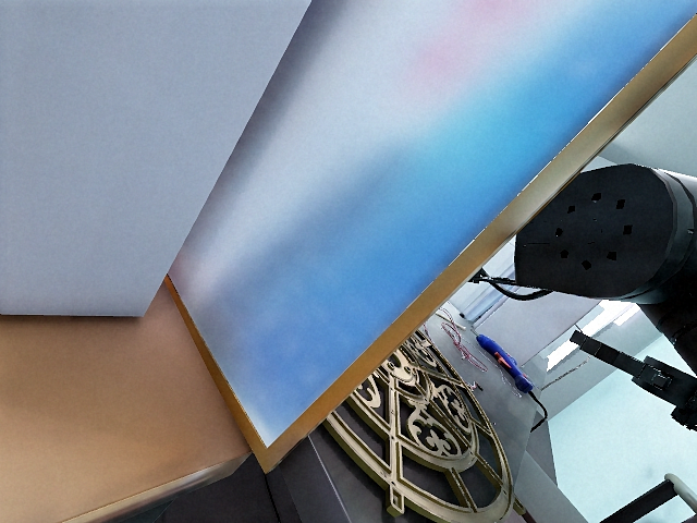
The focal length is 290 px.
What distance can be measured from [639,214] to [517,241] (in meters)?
0.077

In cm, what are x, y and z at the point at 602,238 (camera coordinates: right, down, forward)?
(13.9, -1.3, 16.1)

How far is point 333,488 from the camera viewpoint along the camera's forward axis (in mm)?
141

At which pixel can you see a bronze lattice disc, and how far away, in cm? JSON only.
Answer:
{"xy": [503, 497], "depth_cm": 21.5}

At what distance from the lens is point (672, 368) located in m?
0.471

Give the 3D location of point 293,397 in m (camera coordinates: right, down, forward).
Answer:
(-0.029, 0.071, 0.153)

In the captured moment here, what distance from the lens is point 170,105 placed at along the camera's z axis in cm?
13.0

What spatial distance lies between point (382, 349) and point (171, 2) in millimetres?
162

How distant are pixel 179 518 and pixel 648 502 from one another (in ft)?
4.880

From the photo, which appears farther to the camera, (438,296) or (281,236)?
(281,236)

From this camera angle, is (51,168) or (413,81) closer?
(51,168)

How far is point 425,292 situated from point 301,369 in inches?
3.02

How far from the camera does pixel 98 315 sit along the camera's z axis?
6.30 inches

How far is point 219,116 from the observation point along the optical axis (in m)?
0.145

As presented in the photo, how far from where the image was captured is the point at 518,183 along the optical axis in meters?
0.119

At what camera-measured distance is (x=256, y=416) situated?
16.3 centimetres

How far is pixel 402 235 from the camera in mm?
138

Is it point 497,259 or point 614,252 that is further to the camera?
point 497,259
